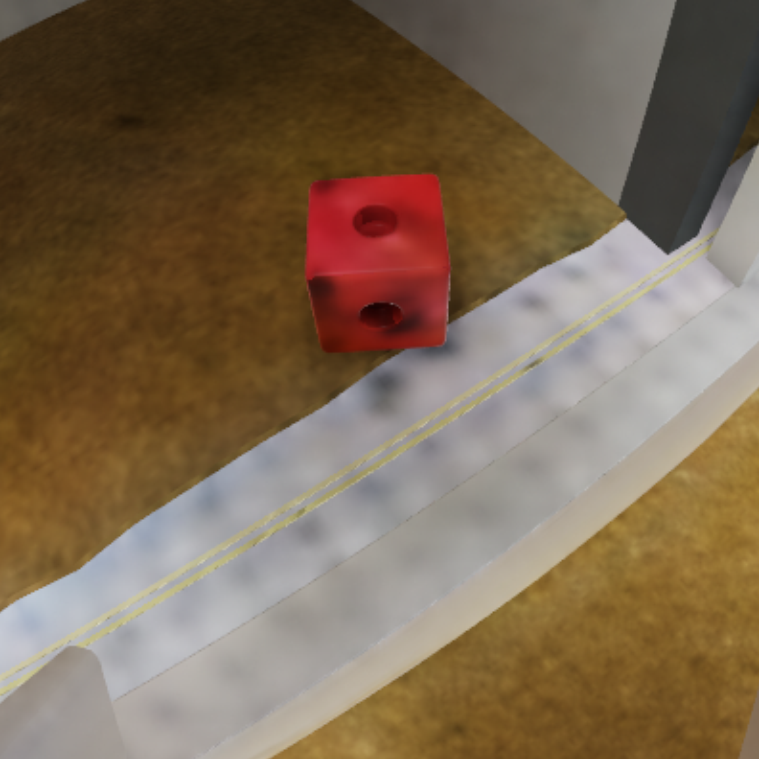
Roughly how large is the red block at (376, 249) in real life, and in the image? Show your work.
Physical size ≈ 4.6 cm
Edge pixels: (372, 176), (382, 350)
Apparent size = √((382 − 372)² + (350 − 176)²) = 174 px
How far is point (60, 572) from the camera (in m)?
0.143
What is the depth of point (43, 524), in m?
0.149
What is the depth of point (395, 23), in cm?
26.7
